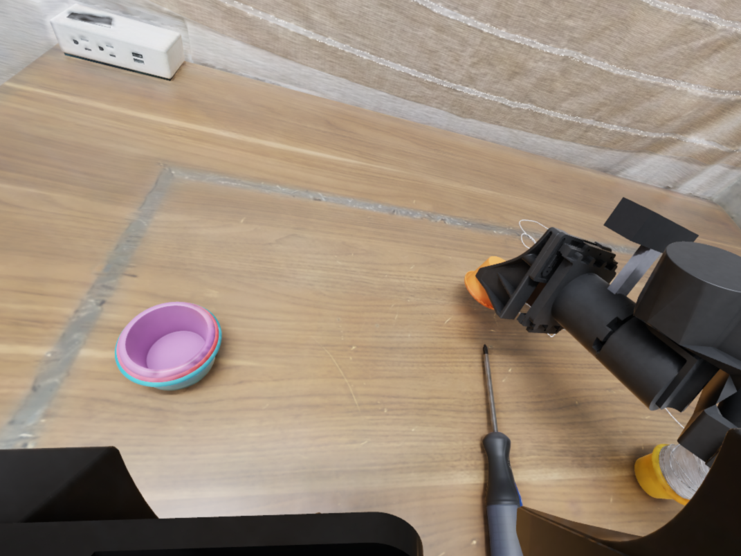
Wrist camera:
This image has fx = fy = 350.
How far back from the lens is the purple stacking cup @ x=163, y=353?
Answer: The camera is 0.311 meters from the purple stacking cup @ x=163, y=353.
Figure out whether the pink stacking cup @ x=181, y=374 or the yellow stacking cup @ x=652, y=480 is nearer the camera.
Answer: The pink stacking cup is closest.
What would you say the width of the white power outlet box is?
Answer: 0.081 meters
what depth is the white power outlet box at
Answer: Around 0.503 meters.
